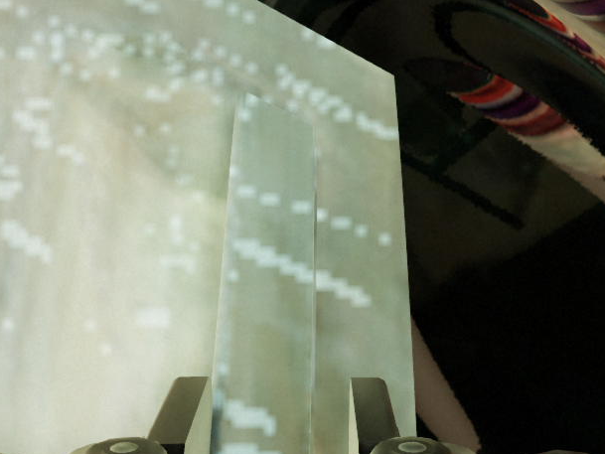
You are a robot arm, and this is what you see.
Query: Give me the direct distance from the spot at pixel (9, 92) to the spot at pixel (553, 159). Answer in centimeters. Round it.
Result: about 46cm
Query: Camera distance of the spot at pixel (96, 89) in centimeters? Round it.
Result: about 22cm
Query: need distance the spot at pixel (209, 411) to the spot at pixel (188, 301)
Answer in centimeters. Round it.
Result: about 4cm
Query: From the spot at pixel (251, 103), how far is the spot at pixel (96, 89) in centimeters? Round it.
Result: about 4cm
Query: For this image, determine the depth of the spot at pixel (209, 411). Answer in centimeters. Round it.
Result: about 18cm
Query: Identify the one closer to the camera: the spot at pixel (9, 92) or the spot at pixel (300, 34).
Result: the spot at pixel (9, 92)
